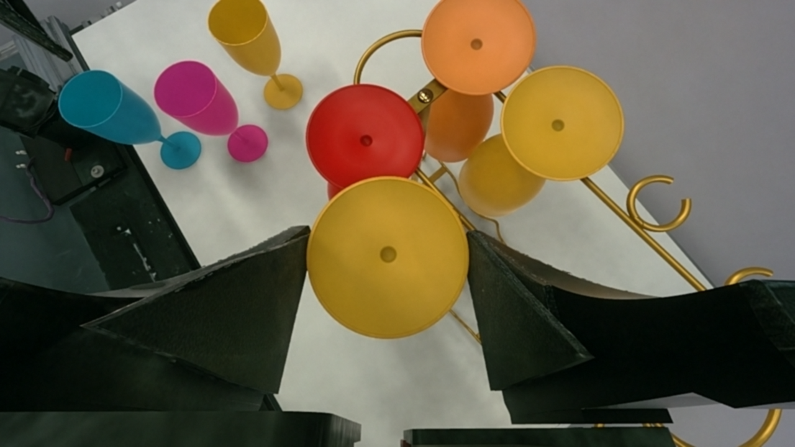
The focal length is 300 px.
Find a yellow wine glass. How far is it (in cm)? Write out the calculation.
Pixel: (363, 265)
Edges: (306, 257), (468, 257)
Apparent span = 468 - 306 = 162 px
Real span: about 7.5 cm
Depth = focal length * real span / apparent span = 300 * 7.5 / 162 = 13.9 cm
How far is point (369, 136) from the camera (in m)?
0.196
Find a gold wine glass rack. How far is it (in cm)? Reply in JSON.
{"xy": [639, 224], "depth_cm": 18.5}
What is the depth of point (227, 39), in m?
0.451
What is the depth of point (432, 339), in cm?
49.2
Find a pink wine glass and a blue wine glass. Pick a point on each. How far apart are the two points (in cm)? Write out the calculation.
Pink wine glass: pixel (206, 112), depth: about 39.3 cm
Blue wine glass: pixel (85, 108), depth: about 42.0 cm
Difference across the image: about 18.8 cm
Depth difference = 42.0 - 39.3 = 2.7 cm
Straight-line distance = sqrt(difference across the image^2 + depth difference^2) = sqrt(18.8^2 + 2.7^2) = 19.0 cm
